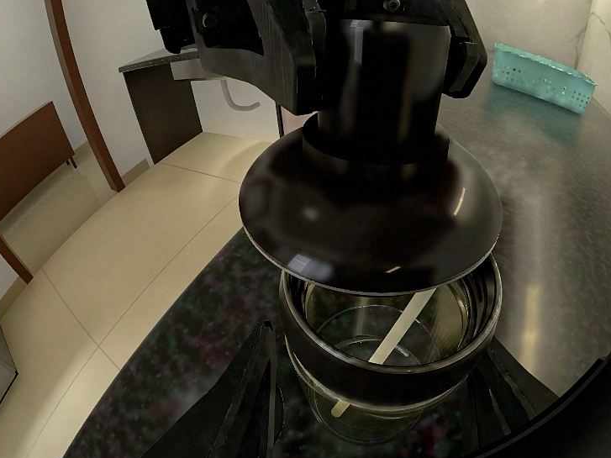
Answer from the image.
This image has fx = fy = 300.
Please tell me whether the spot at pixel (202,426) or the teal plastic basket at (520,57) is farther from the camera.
The teal plastic basket at (520,57).

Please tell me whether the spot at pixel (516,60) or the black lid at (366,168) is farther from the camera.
The spot at pixel (516,60).

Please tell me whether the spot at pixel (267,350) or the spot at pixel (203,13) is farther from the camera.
The spot at pixel (267,350).

